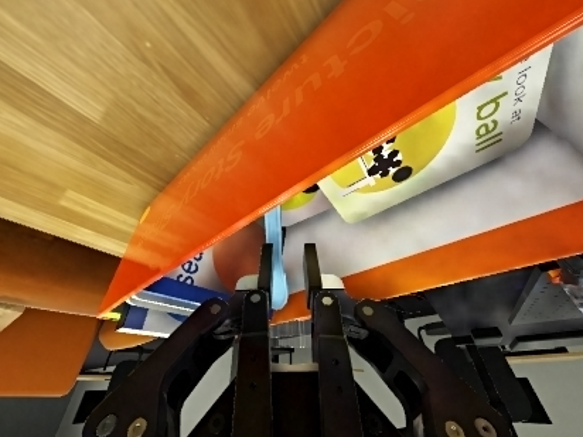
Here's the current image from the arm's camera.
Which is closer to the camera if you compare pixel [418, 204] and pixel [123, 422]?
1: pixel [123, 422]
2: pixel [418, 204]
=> 1
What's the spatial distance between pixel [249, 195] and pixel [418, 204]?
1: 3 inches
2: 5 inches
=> 2
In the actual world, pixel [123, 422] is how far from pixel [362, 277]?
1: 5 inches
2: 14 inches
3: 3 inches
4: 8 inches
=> 1
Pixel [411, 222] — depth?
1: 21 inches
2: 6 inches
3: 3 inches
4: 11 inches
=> 2
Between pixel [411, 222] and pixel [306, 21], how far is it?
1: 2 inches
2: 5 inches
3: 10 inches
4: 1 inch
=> 2
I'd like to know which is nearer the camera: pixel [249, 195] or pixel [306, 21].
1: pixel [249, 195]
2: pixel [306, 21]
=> 1
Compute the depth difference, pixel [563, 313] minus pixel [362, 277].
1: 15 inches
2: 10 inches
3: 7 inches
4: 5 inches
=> 1
